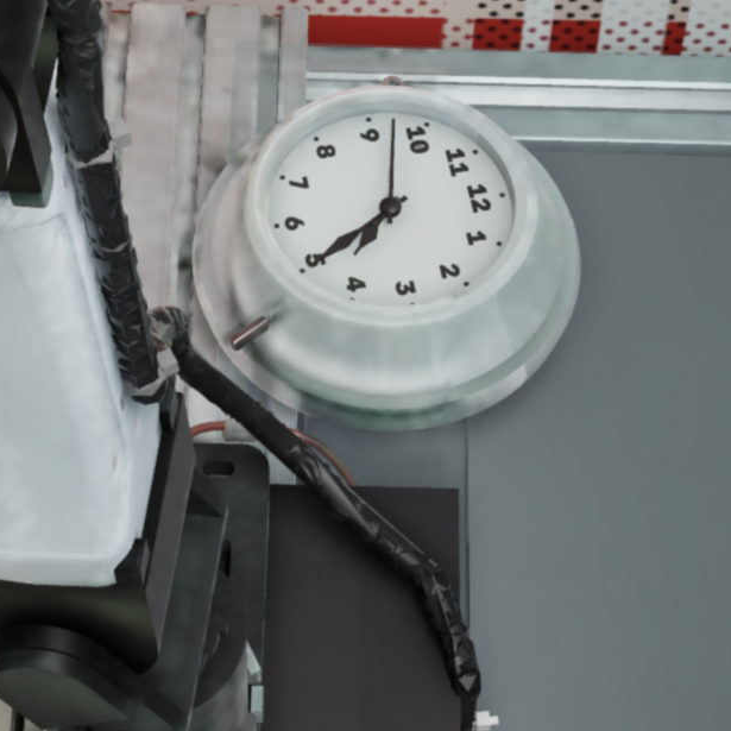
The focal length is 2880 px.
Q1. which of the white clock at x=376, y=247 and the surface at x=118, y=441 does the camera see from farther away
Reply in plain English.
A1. It would be the white clock at x=376, y=247.

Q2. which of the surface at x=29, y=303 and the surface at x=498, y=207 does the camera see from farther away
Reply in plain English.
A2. It would be the surface at x=498, y=207.

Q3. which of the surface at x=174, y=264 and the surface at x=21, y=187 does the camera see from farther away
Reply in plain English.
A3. It would be the surface at x=174, y=264.

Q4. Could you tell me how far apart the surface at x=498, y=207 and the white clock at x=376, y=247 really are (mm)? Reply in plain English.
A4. About 48 millimetres.

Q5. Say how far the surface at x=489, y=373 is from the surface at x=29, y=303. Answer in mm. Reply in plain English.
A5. About 341 millimetres apart.

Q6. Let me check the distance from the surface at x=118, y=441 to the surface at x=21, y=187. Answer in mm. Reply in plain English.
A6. ~150 millimetres

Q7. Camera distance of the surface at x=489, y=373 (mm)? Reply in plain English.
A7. That's 1024 millimetres.

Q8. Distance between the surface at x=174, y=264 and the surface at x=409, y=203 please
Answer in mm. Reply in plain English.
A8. Around 104 millimetres, point to point.

